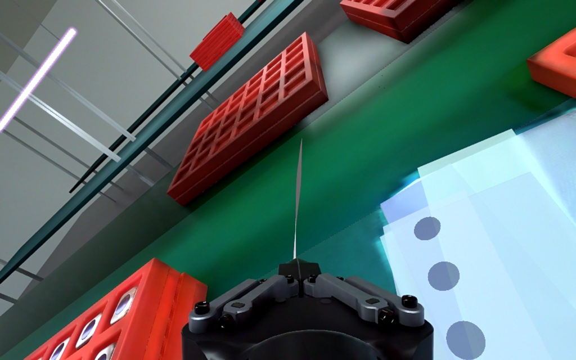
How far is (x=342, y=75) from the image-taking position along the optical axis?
2.179ft

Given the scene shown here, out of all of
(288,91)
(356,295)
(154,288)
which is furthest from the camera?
(288,91)

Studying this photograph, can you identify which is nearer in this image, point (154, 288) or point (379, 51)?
point (154, 288)

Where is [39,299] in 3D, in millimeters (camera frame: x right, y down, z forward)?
(-1033, 496, 1283)

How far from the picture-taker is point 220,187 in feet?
2.369

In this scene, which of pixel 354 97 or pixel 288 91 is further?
pixel 288 91

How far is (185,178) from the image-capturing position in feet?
2.487

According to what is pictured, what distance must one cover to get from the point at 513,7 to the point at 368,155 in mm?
283

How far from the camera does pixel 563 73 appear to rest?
0.882 feet

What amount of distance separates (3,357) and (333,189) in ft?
4.463

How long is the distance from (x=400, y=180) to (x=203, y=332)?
29.7cm

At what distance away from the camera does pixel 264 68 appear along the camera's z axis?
0.960 metres

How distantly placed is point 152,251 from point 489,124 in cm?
72.5

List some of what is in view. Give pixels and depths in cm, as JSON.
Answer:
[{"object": "tray", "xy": [225, 139], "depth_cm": 77.4}, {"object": "translucent sheet", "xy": [439, 180], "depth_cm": 31.2}]

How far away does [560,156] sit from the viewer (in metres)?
0.253

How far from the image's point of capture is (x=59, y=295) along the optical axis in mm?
1088

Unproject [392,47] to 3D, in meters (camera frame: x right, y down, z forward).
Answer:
(0.200, -0.252, 0.588)

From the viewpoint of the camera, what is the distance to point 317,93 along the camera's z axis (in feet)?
2.027
